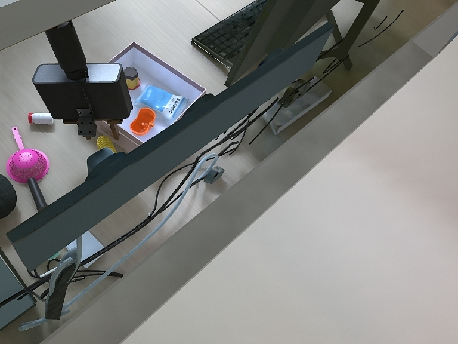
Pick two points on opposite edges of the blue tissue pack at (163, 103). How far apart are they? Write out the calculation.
Physical size ≈ 10.0 cm
Edge pixels: (141, 92), (180, 112)
Apparent size = √((180 - 141)² + (112 - 92)²) = 44 px
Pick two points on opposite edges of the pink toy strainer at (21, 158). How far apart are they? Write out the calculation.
Physical size ≈ 6.3 cm
Edge pixels: (7, 173), (31, 148)
Apparent size = √((31 - 7)² + (173 - 148)²) = 35 px
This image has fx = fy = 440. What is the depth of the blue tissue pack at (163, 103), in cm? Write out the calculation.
Depth = focal length × physical size / apparent size = 440 × 10.0 / 44 = 100.0 cm
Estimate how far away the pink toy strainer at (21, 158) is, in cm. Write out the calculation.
Depth = focal length × physical size / apparent size = 440 × 6.3 / 35 = 79.2 cm
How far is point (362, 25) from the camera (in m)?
1.030
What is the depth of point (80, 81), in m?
0.701
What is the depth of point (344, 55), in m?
1.112
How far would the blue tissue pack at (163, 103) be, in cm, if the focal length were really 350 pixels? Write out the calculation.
Depth = focal length × physical size / apparent size = 350 × 10.0 / 44 = 79.5 cm
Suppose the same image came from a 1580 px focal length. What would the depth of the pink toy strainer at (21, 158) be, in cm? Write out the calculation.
Depth = focal length × physical size / apparent size = 1580 × 6.3 / 35 = 284.4 cm
